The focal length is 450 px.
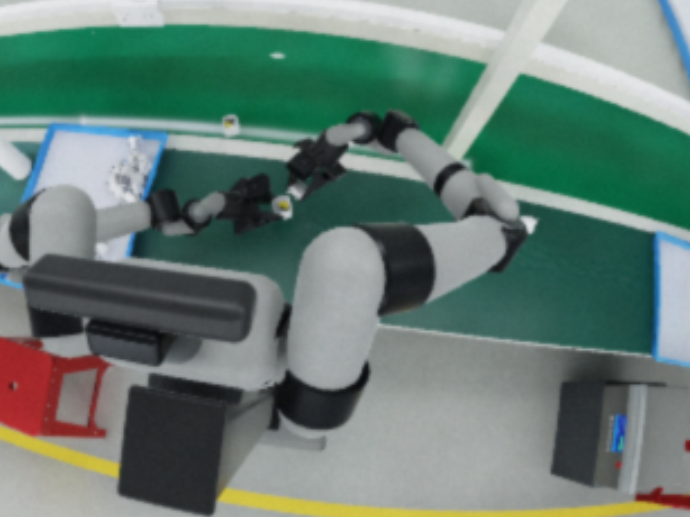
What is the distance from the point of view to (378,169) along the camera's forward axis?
1047 millimetres

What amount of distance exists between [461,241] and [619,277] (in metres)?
0.86

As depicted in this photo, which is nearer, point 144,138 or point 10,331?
point 144,138

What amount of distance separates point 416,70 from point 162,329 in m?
1.09

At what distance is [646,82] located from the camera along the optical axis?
2.178 ft

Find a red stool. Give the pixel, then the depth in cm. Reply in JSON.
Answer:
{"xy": [19, 407], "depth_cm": 105.8}

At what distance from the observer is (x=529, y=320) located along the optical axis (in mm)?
987

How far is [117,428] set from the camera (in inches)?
58.82

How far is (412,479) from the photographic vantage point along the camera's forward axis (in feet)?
5.12

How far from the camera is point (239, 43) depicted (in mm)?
1125

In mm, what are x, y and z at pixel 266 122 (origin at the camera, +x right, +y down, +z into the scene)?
(-191, -339, 1062)

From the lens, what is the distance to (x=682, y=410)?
1230mm

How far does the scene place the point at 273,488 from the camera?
4.926 feet

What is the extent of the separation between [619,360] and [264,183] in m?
1.83

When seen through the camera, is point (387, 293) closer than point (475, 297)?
Yes

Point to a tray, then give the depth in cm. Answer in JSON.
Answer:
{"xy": [679, 309], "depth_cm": 103.5}

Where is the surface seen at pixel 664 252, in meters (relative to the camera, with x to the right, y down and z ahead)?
(0.930, -0.026, 1.074)

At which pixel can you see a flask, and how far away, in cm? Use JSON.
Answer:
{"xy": [10, 156], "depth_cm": 86.3}

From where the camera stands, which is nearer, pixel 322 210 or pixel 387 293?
pixel 387 293

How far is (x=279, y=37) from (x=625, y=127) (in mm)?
1094
